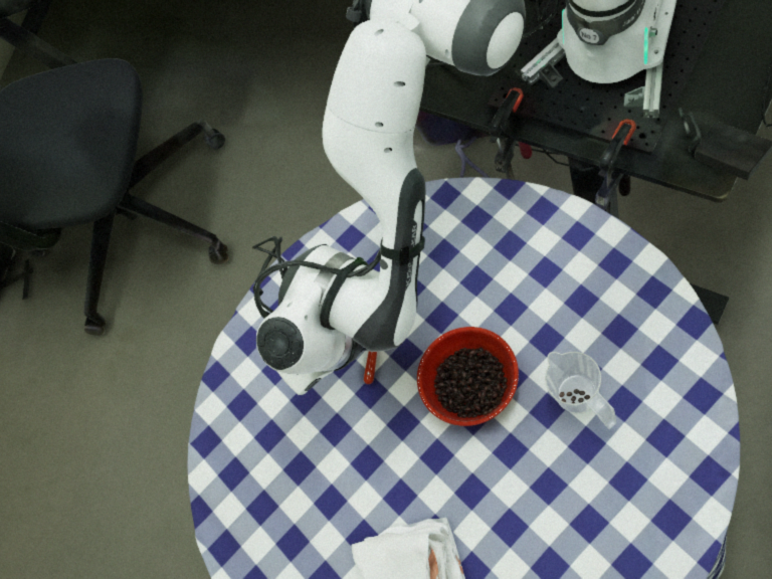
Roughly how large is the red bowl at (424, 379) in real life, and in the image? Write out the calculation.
Physical size: about 16.3 cm
Edges: (417, 376), (518, 376)
Size in pixels = 518 - 417 = 101 px
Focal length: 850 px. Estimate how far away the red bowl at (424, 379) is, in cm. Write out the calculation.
Depth = focal length * physical size / size in pixels = 850 * 16.3 / 101 = 137.2 cm
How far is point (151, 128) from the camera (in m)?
2.789
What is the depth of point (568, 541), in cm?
127.2
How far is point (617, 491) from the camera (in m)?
1.282
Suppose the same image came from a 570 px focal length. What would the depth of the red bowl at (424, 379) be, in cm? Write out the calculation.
Depth = focal length * physical size / size in pixels = 570 * 16.3 / 101 = 92.0 cm
